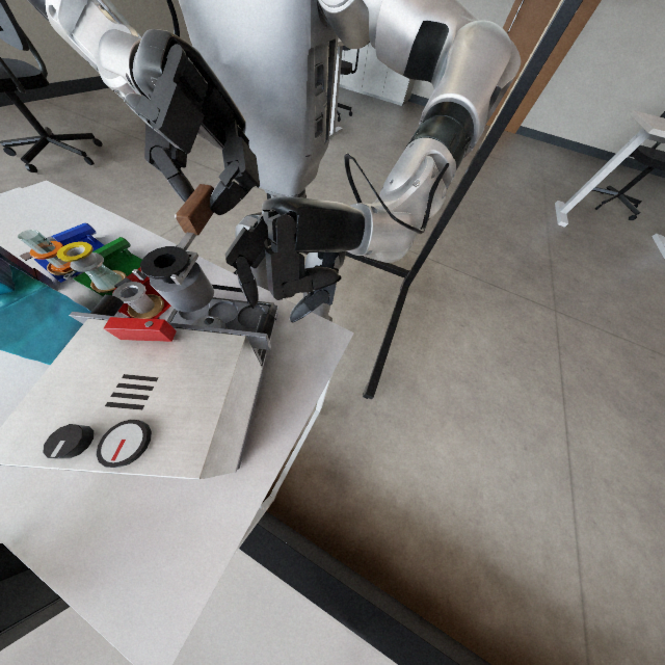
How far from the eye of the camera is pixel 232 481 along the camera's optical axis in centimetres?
25.1

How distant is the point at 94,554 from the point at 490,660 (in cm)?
120.6

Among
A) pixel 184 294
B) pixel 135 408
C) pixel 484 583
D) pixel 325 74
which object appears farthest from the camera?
pixel 484 583

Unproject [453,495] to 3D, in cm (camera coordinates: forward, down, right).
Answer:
(89.2, 68.4, 51.0)

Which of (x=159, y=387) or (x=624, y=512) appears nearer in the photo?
(x=159, y=387)

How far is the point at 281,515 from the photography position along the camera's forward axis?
79.8 centimetres

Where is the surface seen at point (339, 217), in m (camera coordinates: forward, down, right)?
(0.165, -0.089, 0.005)

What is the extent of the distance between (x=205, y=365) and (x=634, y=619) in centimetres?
166.2

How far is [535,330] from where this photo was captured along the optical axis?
1.408m

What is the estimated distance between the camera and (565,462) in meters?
1.006

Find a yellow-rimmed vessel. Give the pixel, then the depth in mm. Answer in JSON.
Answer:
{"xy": [73, 249], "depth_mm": 315}

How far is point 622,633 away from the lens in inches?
29.12

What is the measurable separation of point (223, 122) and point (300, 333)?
0.265 metres

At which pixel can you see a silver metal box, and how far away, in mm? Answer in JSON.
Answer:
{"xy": [188, 396], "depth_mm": 185}

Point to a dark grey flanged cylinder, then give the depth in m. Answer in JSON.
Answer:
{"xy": [177, 295], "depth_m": 0.207}

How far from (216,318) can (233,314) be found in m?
0.042

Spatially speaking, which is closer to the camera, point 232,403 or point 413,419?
point 232,403

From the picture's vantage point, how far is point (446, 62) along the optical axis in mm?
211

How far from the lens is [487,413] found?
42.82 inches

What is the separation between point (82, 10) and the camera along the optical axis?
0.206m
